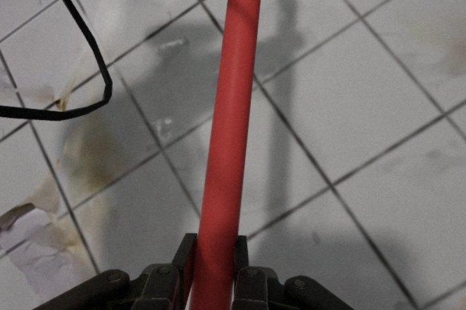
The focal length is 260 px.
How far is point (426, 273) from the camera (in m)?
0.274
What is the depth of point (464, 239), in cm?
27.3
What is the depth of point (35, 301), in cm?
34.1
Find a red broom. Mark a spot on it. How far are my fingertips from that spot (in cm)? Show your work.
Where the fingertips would meet: pixel (216, 250), depth ≈ 15.4 cm
Red broom: pixel (221, 166), depth ≈ 14.6 cm
Forward = object depth - fingertip depth = 14.6 - 15.4 = -0.8 cm
Right of the fingertips ≈ 0.4 cm
Down from the fingertips ≈ -5.0 cm
Distance = sqrt(forward^2 + right^2 + down^2) = sqrt((-0.8)^2 + 0.4^2 + (-5.0)^2) = 5.1 cm
